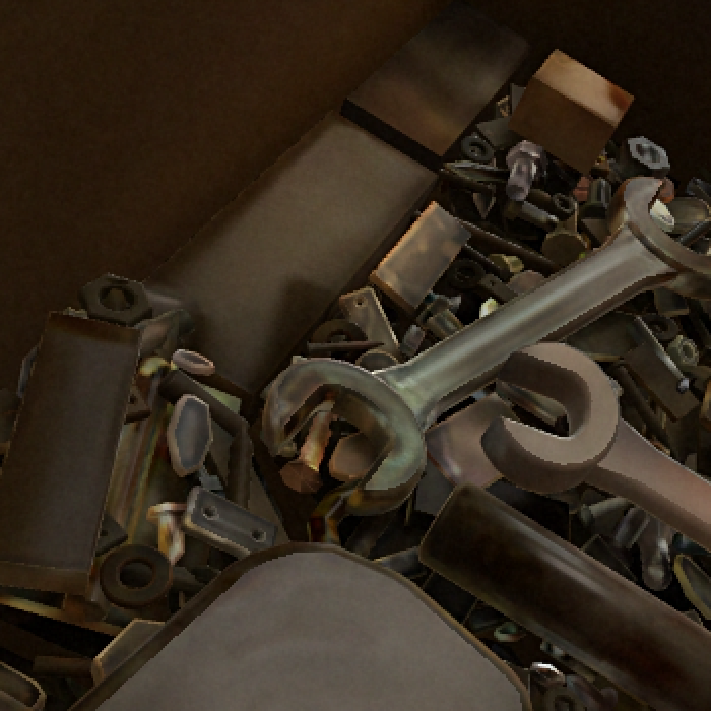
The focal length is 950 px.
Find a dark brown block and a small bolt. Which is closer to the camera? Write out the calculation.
Dark brown block: at (84, 403), depth ≈ 12.0 cm
Small bolt: at (527, 165), depth ≈ 20.1 cm
Comparison: 12.0 < 20.1
Closer: dark brown block
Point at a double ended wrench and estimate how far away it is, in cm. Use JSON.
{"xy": [415, 395], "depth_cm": 15.3}
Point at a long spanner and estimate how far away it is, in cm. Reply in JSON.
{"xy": [618, 445], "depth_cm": 15.4}
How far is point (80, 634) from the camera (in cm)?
12.0
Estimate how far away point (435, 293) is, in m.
0.190
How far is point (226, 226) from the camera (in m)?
0.172
